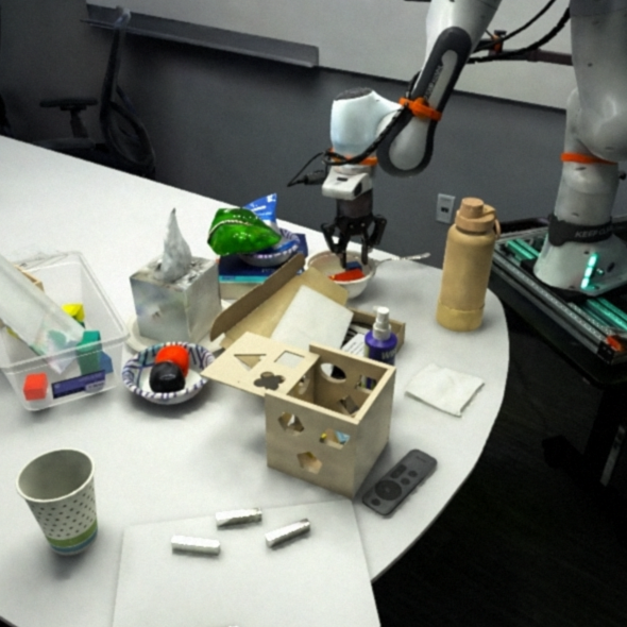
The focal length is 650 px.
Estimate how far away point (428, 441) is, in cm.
103.0
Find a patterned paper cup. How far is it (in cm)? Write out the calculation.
Position in the image: (65, 490)
Endpoints: (54, 449), (58, 553)
Span in pixels = √((58 - 54)² + (553 - 449)²) = 104 px
Real span ≈ 13.1 cm
Depth = focal length · real span / span in pixels = 650 · 13.1 / 104 = 81.9 cm
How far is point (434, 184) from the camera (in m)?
2.622
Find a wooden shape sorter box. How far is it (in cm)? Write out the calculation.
Position in the image: (316, 394)
Endpoints: (274, 469), (314, 342)
Span in pixels = √((314 - 274)² + (469 - 342)²) = 133 px
Real span ≈ 19.7 cm
Depth = focal length · real span / span in pixels = 650 · 19.7 / 133 = 96.3 cm
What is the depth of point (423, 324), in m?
1.314
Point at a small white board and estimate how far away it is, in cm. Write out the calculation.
Position in the image: (253, 597)
Endpoints: (115, 602), (365, 560)
Span in pixels = √((365 - 115)² + (602 - 560)²) = 254 px
Real span ≈ 30.5 cm
Depth = focal length · real span / span in pixels = 650 · 30.5 / 254 = 78.1 cm
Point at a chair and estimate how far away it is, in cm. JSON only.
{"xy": [136, 163], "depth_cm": 273.2}
